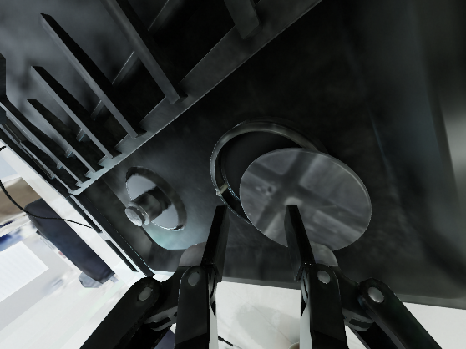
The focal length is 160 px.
(1) Fingertips to pixel (14, 42), what's the distance (inches)? A rough figure will do.
Solution: ~11 in
